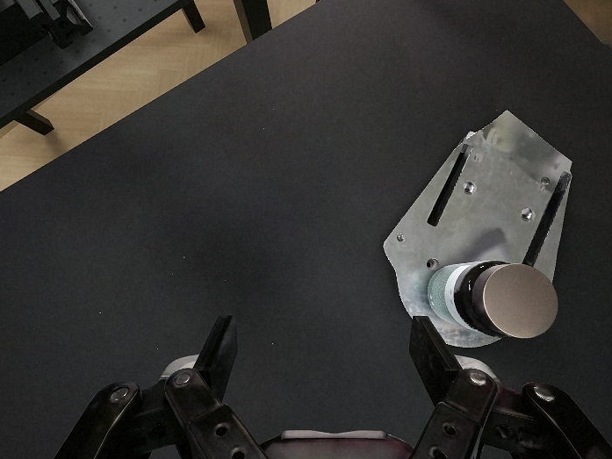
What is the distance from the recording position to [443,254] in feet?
1.171

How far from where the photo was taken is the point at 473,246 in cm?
35.7

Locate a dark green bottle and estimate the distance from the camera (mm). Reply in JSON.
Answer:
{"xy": [522, 286], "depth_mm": 235}

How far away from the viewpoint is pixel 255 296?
382mm

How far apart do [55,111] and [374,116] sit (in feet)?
4.708

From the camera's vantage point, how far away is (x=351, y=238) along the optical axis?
0.388 meters

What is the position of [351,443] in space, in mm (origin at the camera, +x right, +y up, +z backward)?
(13, -60, -88)

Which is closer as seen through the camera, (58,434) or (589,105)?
(58,434)

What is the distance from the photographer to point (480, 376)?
0.108 meters

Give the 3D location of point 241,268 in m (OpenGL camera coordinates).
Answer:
(-0.079, -0.047, -0.389)

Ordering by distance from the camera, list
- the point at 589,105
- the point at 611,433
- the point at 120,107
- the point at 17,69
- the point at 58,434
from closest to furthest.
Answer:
the point at 611,433
the point at 58,434
the point at 589,105
the point at 17,69
the point at 120,107

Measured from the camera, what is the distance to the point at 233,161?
1.348 feet

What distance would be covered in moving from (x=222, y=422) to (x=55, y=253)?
43.3cm

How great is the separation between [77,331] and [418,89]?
0.525 meters

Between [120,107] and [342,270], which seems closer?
[342,270]

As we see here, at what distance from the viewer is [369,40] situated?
42.9cm

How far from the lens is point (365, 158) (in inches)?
15.86

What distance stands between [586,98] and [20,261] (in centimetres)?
74.8
